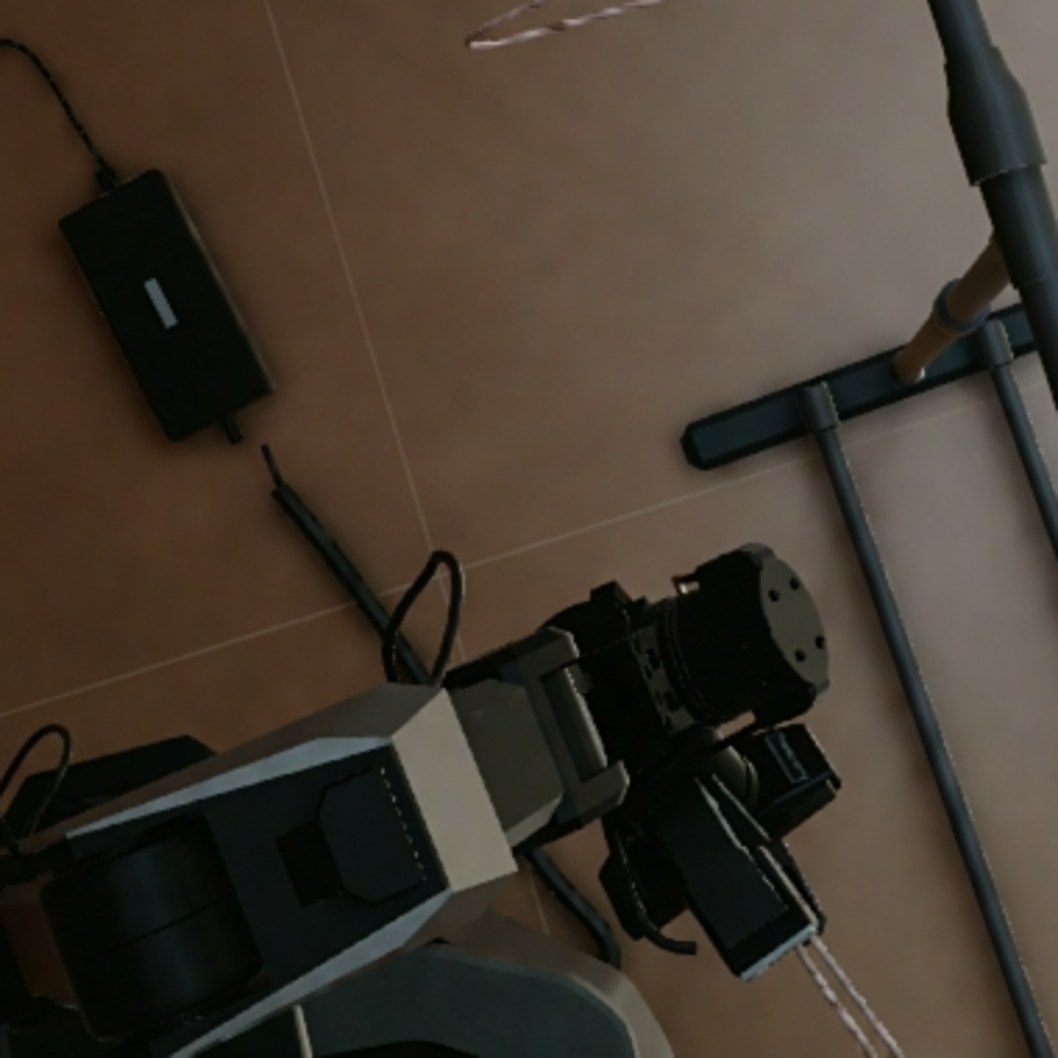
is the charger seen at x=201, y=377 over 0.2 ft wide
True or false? true
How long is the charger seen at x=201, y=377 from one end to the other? I'd say 0.8 ft.
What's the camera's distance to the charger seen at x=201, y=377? 6.8 ft.
